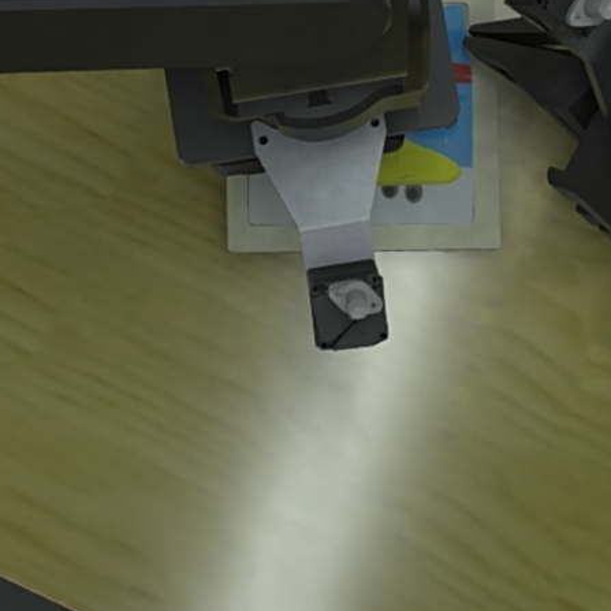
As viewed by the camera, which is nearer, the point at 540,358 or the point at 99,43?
the point at 99,43

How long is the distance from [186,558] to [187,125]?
0.19m

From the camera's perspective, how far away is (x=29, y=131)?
0.96 metres

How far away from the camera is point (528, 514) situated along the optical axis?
3.104 feet

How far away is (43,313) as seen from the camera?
95.2 cm

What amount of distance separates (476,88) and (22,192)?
0.618 ft

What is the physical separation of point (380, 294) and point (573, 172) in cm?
9.3

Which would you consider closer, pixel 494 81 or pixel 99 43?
pixel 99 43

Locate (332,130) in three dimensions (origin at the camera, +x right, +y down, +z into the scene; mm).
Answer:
(9, -59, 805)

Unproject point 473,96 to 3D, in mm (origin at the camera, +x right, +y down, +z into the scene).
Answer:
(68, -85, 960)

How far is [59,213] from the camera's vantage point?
3.138 feet

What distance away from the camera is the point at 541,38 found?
91.2 cm

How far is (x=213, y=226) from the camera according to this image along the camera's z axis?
957 millimetres

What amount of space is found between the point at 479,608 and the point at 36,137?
0.26m

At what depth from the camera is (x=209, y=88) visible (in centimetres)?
77.0

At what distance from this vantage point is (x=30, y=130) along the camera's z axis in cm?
96.0

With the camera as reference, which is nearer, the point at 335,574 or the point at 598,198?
the point at 598,198
